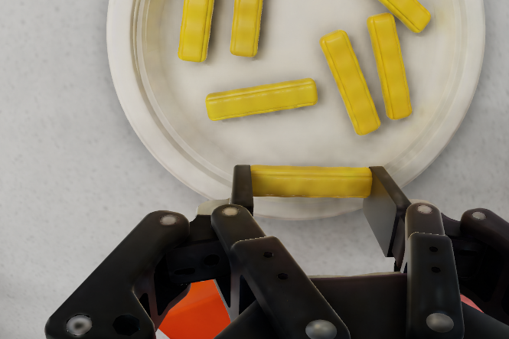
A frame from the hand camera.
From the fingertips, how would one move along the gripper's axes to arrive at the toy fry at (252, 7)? left 0.9 inches, up 2.8 inches, forward 1.1 inches
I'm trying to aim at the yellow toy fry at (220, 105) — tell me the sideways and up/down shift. left 1.5 inches, up 1.0 inches
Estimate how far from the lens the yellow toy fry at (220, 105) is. 7.6 inches
